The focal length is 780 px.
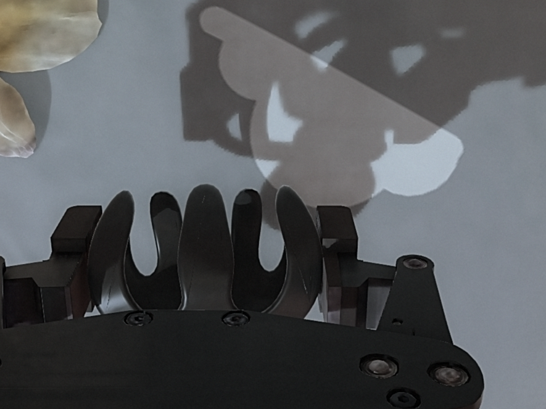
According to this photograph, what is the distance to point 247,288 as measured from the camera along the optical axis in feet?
0.623

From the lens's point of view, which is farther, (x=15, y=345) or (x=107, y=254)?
(x=107, y=254)

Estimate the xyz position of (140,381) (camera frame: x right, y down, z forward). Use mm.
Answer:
(-19, 26, 114)

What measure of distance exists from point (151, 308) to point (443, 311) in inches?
2.92

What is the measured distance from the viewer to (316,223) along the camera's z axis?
0.596 feet

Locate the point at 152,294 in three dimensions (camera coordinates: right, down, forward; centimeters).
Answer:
(-2.9, 2.2, 18.7)

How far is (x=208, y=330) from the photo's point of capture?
0.417ft

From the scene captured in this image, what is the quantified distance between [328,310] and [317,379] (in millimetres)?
41

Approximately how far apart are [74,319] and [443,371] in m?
0.060

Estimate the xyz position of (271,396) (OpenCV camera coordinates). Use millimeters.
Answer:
(0, 27, 112)

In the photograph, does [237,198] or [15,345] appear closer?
[15,345]

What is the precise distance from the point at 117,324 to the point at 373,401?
44 mm

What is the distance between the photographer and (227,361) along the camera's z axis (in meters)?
0.119

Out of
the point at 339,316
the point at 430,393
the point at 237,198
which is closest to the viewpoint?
the point at 430,393

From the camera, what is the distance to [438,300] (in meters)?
0.144

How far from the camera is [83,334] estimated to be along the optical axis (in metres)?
0.126

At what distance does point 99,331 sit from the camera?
0.127 m

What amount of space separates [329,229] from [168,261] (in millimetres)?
43

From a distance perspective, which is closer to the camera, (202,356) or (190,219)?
(202,356)

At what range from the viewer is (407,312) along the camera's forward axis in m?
0.140

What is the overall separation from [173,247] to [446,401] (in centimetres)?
9.4

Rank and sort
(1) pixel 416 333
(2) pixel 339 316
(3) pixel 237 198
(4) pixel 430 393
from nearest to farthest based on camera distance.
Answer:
(4) pixel 430 393, (1) pixel 416 333, (2) pixel 339 316, (3) pixel 237 198

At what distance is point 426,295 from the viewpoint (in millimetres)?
145
